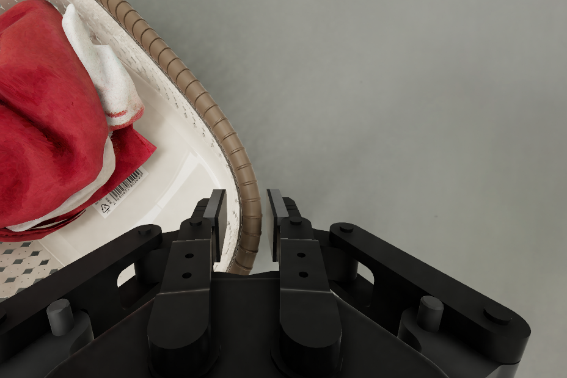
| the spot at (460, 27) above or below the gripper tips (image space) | above |
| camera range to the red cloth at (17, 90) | 18.9 cm |
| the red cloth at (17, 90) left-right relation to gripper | left |
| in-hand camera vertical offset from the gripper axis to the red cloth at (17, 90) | up: 6.0 cm |
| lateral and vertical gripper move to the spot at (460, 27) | right: 20.3 cm / up: 11.4 cm |
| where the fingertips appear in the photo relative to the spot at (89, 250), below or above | above |
